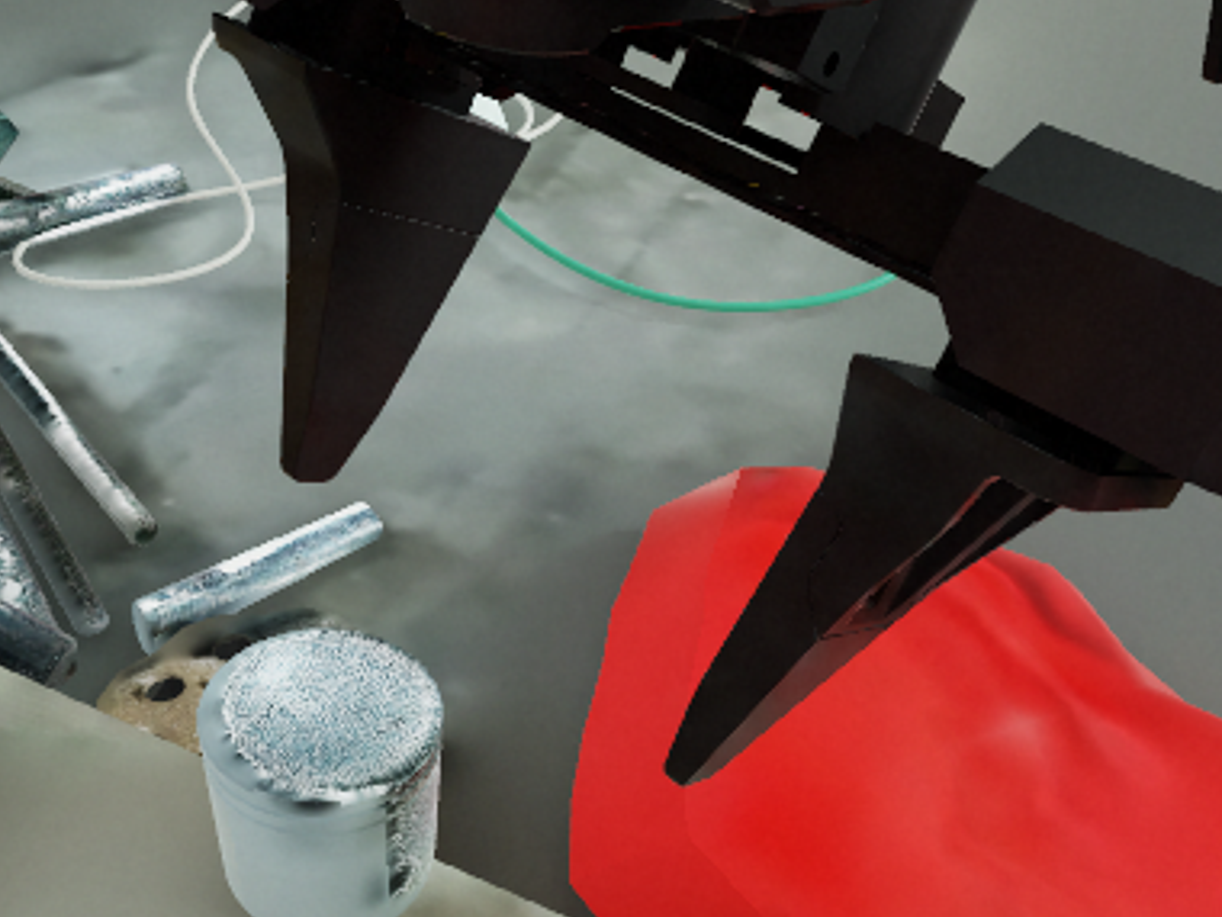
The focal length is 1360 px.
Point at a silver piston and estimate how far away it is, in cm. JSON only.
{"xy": [319, 822], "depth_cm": 33.4}
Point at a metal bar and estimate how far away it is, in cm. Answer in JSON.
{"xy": [139, 529], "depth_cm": 63.7}
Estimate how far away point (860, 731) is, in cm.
47.0
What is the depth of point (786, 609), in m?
0.18
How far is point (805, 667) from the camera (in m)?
0.18
